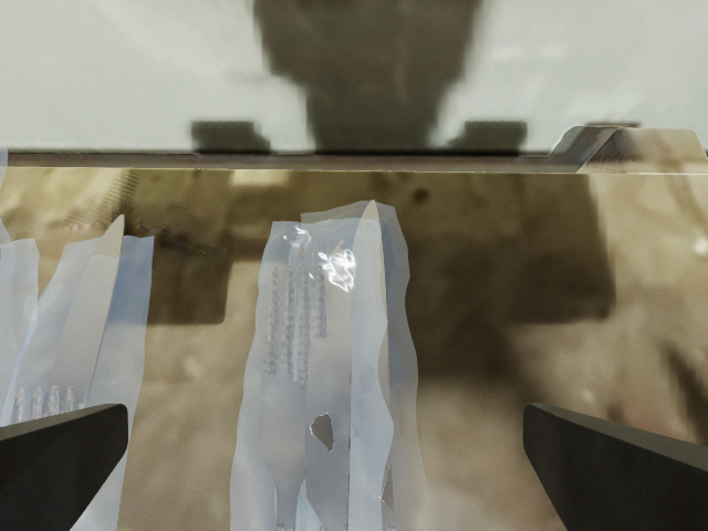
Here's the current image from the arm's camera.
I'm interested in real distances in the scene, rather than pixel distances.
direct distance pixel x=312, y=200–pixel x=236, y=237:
3.5 cm
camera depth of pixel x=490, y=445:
11.6 cm
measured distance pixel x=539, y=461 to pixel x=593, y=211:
11.9 cm
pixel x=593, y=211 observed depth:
15.1 cm
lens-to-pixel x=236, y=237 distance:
14.6 cm
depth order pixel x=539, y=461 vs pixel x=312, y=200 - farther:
pixel x=312, y=200
